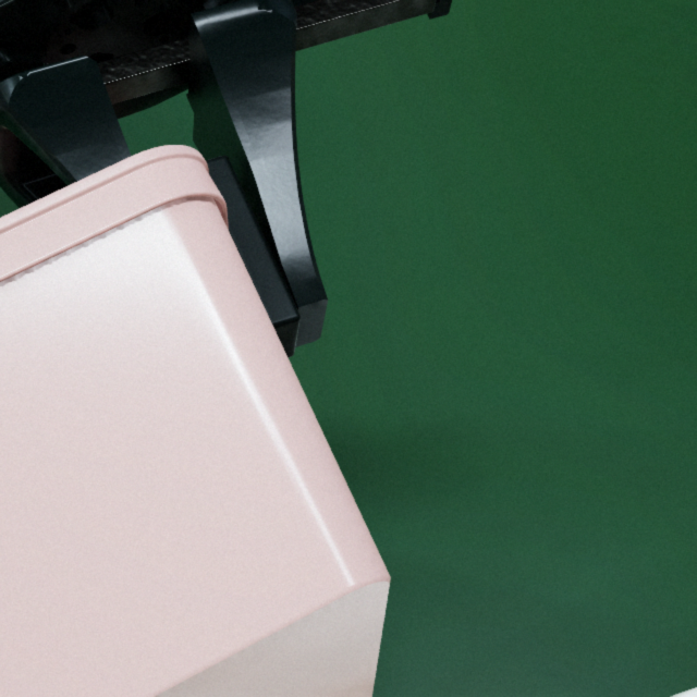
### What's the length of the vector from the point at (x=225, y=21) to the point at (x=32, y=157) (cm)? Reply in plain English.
From the point at (x=225, y=21) to the point at (x=32, y=157) it is 5.5 cm.

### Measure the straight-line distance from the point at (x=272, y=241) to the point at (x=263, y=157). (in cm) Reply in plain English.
distance from the point at (x=272, y=241) to the point at (x=263, y=157) is roughly 1.9 cm

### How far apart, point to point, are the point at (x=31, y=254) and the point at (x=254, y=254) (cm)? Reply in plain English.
The distance of the point at (x=31, y=254) from the point at (x=254, y=254) is about 5.8 cm.

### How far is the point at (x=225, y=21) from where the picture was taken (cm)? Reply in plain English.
As far as I can tell, the point at (x=225, y=21) is 41.6 cm from the camera.

